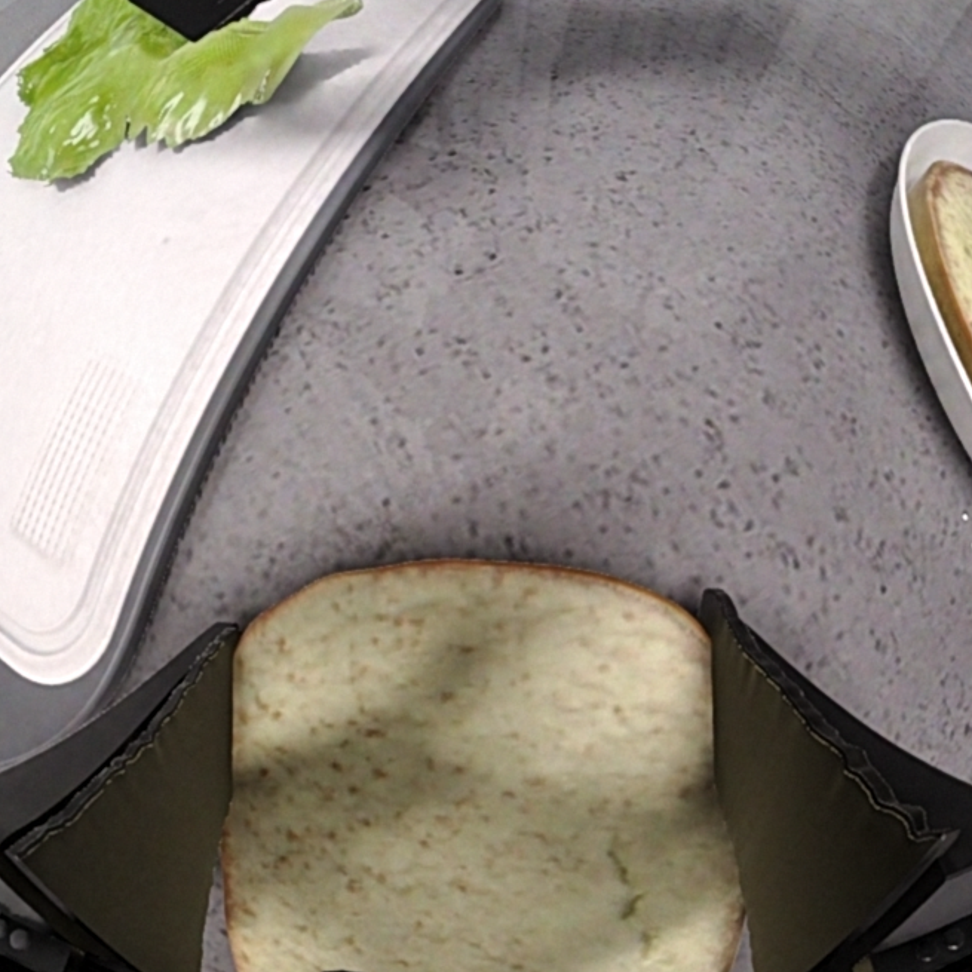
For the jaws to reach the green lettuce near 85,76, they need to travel 6 in to the left, 6 in up and 4 in forward.
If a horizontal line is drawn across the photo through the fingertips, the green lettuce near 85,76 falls above it.
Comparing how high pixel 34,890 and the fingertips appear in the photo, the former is lower.
